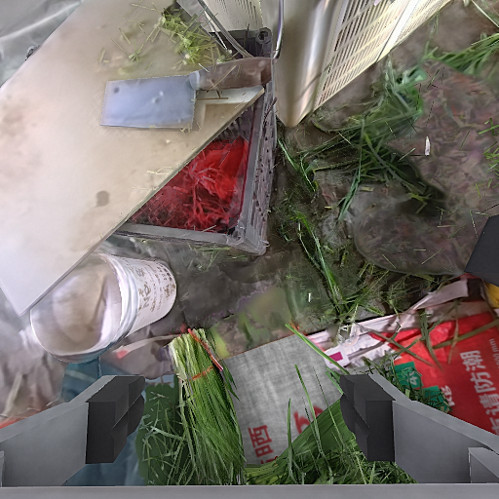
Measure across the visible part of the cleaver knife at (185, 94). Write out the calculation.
True size ~ 8.2 cm
Edge pixels: (183, 75), (191, 126)
Apparent size = sqrt((191 - 183)**2 + (126 - 75)**2) = 52 px
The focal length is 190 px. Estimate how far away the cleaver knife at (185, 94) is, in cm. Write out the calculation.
Depth = focal length * true size / apparent size = 190 * 8.2 / 52 = 30.0 cm
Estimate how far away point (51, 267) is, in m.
0.32
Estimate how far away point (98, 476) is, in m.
0.52
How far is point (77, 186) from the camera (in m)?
0.32
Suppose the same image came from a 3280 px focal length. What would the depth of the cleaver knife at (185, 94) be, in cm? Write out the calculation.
Depth = focal length * true size / apparent size = 3280 * 8.2 / 52 = 517.2 cm
